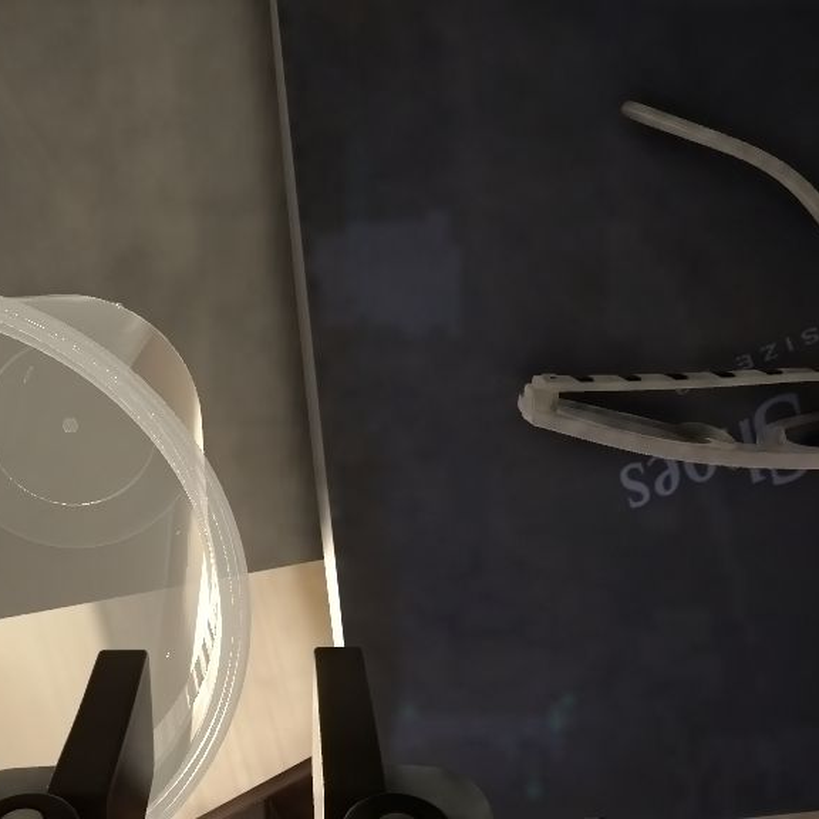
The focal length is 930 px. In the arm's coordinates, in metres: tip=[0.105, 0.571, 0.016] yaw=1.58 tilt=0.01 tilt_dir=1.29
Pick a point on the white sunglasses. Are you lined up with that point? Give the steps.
White sunglasses: at (789, 451)
Going straight down, the gripper lands at: (238, 651)
Gap right in the picture ≈ 0.135 m
Gap up in the picture ≈ 0.013 m
Picture right, in the arm's axes = (cos(yaw), sin(yaw)) = (cos(1.58), sin(1.58)) = (-0.009, 1.000)
Picture up, in the arm's axes = (-sin(yaw), cos(yaw)) = (-1.000, -0.009)
Move = gap right * picture right + gap up * picture up = 0.135 * (-0.009, 1.000) + 0.013 * (-1.000, -0.009) = (-0.014, 0.135) m
New position = tip + move = (0.105, 0.571) + (-0.014, 0.135) = (0.091, 0.706) m
Distance to move = sqrt((-0.014)^2 + 0.135^2) = 0.136 m
Lined up (within 0.02 m)? 0.136 >= 0.02, so no
